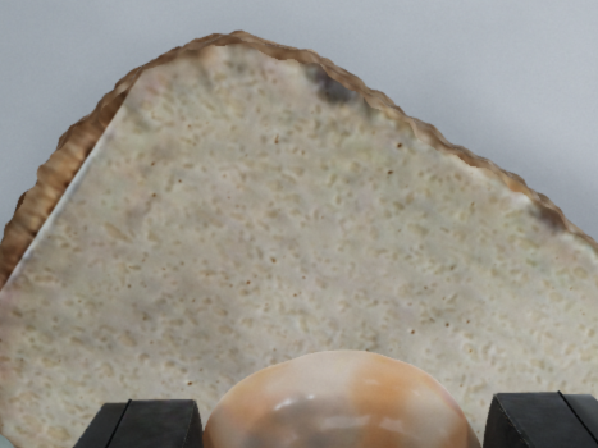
the point at column 266, row 261 distance from lens - 146 millimetres
point-to-point distance the point at column 223, row 120–the point at column 290, row 234 - 23 millimetres
depth reading for the point at column 594, row 424 - 103 millimetres
sensor-to-point at column 387, row 112 distance - 140 millimetres
range to the point at column 290, row 234 - 145 millimetres
